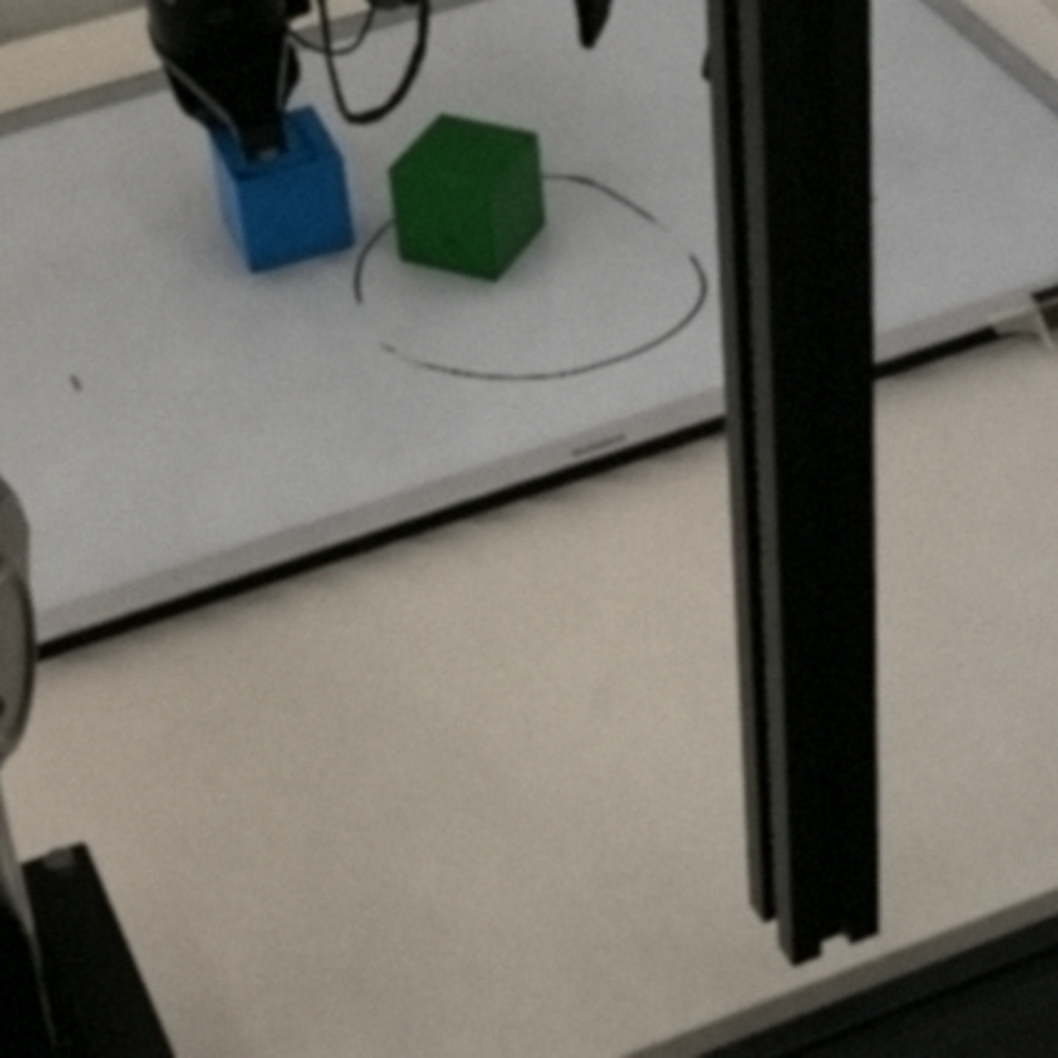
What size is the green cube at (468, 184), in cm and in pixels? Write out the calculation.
Physical size ≈ 6.7 cm
Edges: (450, 273), (482, 121)
Apparent size = sqrt((482 - 450)^2 + (273 - 121)^2) = 155 px
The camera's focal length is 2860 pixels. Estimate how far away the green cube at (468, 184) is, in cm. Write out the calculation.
Distance = focal length * physical size / apparent size = 2860 * 6.7 / 155 = 123.6 cm
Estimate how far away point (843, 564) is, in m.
0.777
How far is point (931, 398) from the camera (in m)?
1.143
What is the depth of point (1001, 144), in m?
1.264
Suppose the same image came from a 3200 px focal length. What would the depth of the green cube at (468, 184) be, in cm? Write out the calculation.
Distance = focal length * physical size / apparent size = 3200 * 6.7 / 155 = 138.3 cm
